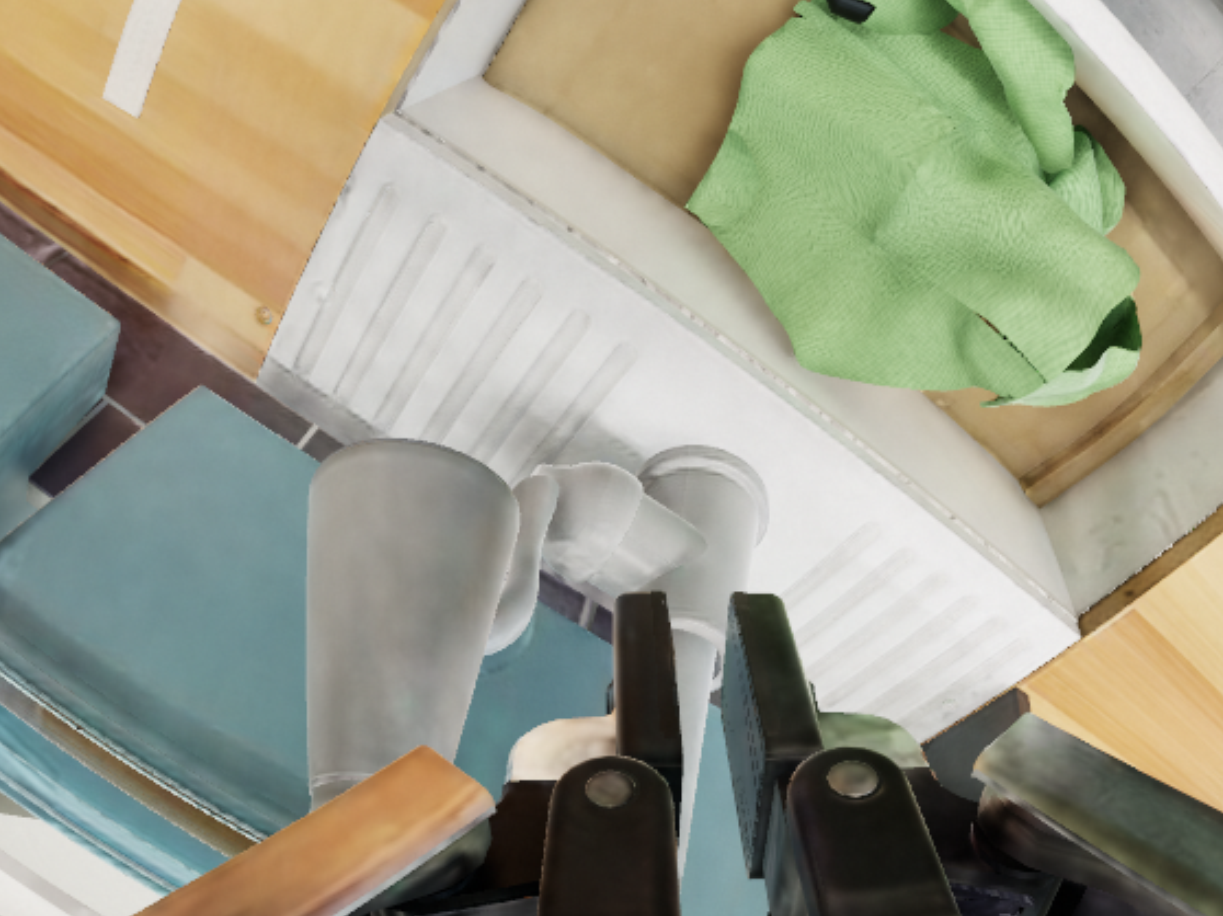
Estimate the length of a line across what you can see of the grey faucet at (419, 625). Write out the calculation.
Actual span ≈ 3.0 cm
Edge pixels: (307, 625), (490, 625)
Span in the image = 490 - 307 = 183 px
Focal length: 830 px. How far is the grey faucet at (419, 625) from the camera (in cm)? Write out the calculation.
Depth = focal length × actual span / span in the image = 830 × 3.0 / 183 = 13.6 cm
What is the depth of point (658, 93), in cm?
30.2
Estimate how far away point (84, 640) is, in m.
0.160
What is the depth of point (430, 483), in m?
0.130
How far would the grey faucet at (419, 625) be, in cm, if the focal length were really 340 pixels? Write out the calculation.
Depth = focal length × actual span / span in the image = 340 × 3.0 / 183 = 5.6 cm
